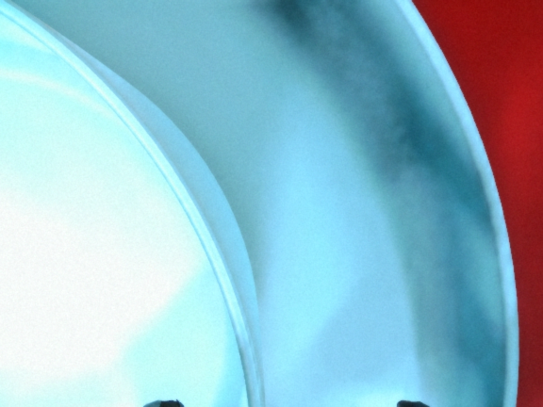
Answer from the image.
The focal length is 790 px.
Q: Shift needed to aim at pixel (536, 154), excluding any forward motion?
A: right by 1.6 in; up by 0.7 in
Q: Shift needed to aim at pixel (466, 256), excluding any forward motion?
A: right by 1.0 in; up by 0.3 in
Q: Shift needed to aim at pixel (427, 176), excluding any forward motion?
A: right by 0.8 in; up by 0.6 in
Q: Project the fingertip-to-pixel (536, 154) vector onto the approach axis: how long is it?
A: about 1.9 in
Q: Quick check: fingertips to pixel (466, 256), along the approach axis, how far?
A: about 1.3 in
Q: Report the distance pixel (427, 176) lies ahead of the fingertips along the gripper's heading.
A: about 1.7 in
